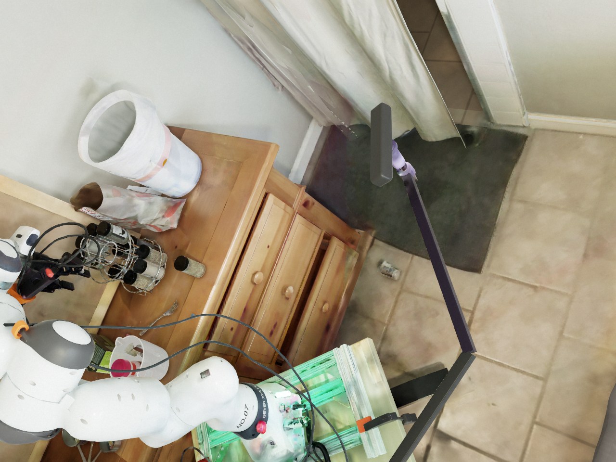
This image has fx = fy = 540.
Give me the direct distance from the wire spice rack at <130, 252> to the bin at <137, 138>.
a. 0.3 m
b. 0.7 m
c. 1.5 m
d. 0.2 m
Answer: a.
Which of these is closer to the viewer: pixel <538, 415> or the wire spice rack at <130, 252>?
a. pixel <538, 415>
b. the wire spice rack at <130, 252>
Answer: b.
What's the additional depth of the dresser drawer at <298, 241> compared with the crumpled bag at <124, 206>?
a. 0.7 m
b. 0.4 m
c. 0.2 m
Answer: b.
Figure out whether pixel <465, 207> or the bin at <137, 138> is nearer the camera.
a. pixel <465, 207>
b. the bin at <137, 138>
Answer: b.
